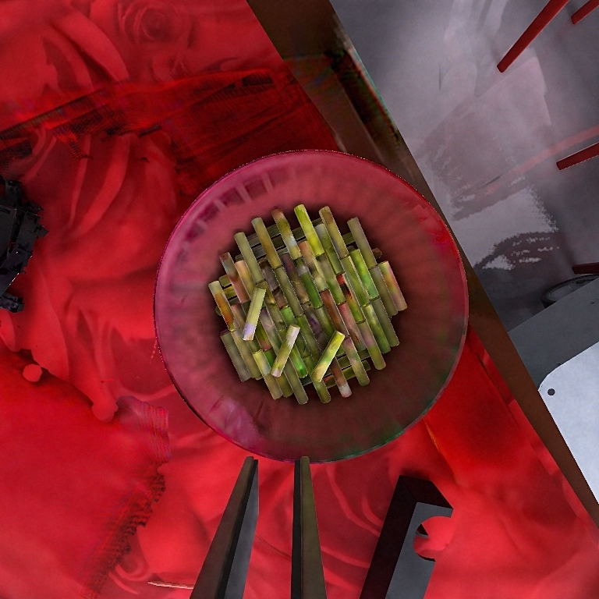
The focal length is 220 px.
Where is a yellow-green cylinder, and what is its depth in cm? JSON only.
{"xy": [249, 328], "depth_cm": 14.7}
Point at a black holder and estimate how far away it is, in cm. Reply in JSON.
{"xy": [412, 499], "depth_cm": 15.8}
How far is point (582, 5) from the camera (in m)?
0.675
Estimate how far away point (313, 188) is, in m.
0.142
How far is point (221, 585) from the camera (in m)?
0.063
